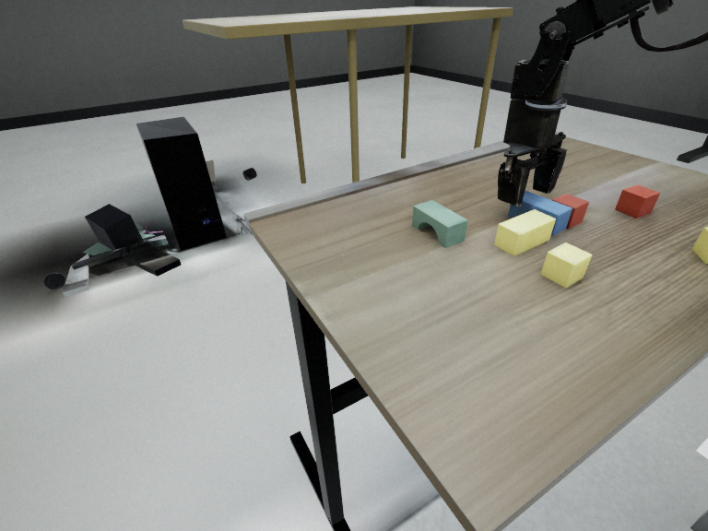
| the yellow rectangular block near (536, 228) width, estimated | 1.5 in |
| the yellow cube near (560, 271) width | 1.6 in |
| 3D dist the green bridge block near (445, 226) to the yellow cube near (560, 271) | 4.7 in |
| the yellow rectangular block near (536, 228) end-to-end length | 2.8 in |
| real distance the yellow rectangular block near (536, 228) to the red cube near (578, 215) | 3.3 in |
